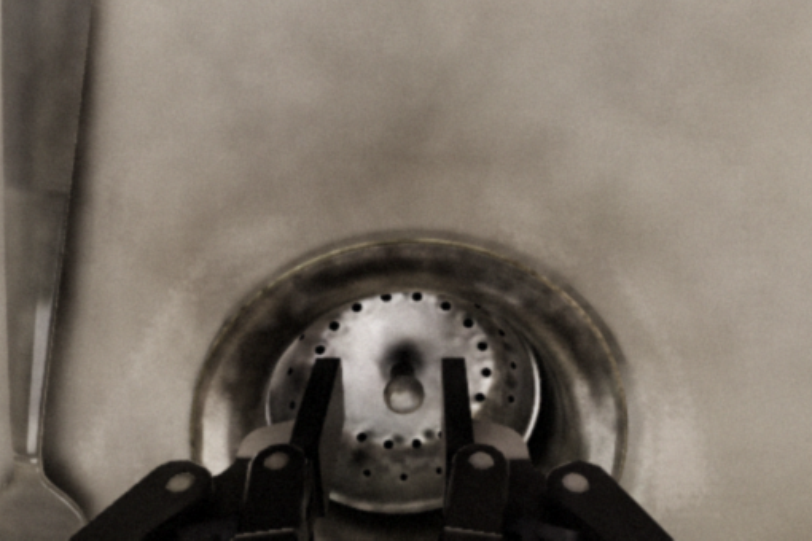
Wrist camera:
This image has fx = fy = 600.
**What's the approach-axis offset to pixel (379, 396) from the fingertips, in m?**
0.018

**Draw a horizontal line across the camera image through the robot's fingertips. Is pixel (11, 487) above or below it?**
below

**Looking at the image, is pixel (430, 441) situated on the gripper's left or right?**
right

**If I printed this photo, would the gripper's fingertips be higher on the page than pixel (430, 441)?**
yes

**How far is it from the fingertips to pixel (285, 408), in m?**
0.035

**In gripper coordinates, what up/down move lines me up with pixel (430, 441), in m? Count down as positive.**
0.034

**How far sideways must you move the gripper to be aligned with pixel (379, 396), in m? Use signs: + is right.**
-0.005

